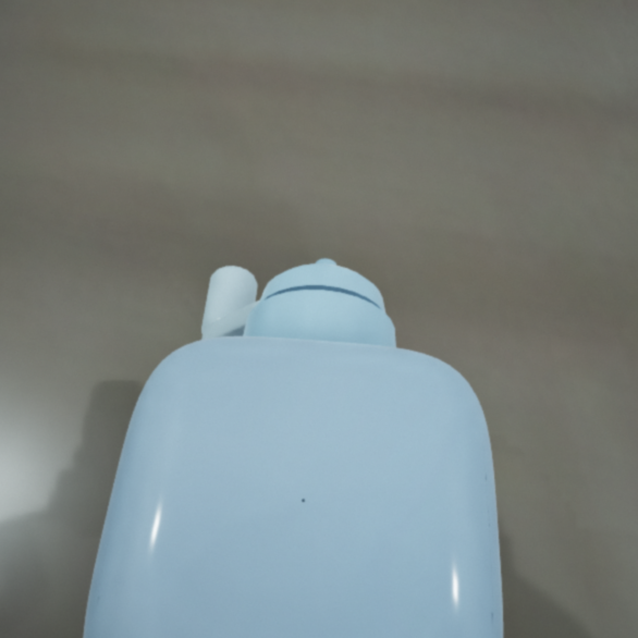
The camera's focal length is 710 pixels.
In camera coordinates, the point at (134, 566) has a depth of 8.8 cm.
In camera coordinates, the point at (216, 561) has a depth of 8.8 cm.
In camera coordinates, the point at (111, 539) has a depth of 9.2 cm.
